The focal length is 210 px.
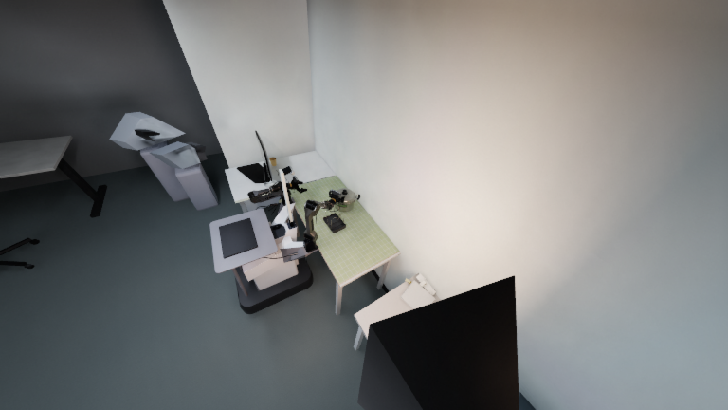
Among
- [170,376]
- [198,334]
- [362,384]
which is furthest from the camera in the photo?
[198,334]

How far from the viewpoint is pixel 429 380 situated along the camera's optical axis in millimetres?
440

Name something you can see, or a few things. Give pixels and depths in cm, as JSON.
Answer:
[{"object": "monitor", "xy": [251, 172], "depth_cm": 235.3}]

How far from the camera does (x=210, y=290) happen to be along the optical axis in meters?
2.124

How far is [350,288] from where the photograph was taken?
229.7 centimetres

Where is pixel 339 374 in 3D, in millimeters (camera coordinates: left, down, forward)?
(202, 1416, 1758)

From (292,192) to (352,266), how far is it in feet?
3.445

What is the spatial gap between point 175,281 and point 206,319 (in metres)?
0.584

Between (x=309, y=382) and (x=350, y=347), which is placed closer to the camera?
(x=309, y=382)

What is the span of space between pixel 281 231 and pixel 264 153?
734 millimetres

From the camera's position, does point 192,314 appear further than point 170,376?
Yes

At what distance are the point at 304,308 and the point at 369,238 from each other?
3.276 feet

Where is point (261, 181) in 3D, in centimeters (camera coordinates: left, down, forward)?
(110.3, -24.9, 225.4)

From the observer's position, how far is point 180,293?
6.806 ft

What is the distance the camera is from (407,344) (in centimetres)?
44.4

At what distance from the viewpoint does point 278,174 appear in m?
2.340

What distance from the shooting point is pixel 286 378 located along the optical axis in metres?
1.705

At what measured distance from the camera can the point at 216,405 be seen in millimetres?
1553
